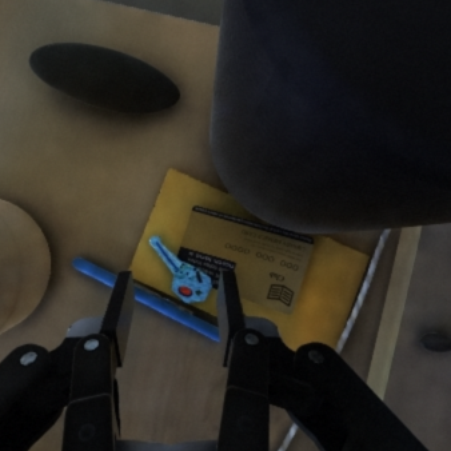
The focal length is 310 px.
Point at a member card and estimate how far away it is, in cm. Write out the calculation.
Pixel: (259, 255)
Endpoints: (181, 240), (304, 277)
Span in the image = sqrt((304 - 181)^2 + (277 - 240)^2) = 128 px
Actual span ≈ 8.6 cm
Depth = focal length * actual span / span in the image = 310 * 8.6 / 128 = 20.8 cm
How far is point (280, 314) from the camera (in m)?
0.207
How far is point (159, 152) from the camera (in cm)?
21.7
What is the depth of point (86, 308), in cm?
21.3
